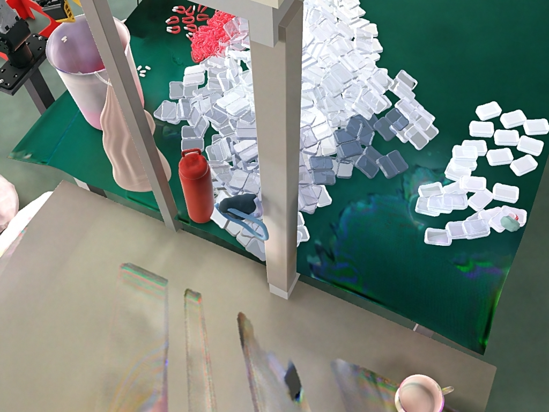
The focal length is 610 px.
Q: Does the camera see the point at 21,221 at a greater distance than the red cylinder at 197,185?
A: Yes
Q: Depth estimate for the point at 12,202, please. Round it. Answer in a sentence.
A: Looking through the camera, the point at 12,202 is about 2.2m away.
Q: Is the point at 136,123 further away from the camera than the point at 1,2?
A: No
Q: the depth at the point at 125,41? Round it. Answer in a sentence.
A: The z-distance from the camera to the point at 125,41 is 1.5m.
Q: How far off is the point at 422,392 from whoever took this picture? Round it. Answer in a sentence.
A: Along the camera's viewing axis, the point at 422,392 is 1.3m out.
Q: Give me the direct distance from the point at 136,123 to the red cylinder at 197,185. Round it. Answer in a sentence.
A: Taking depth into account, the point at 136,123 and the red cylinder at 197,185 are 0.2m apart.
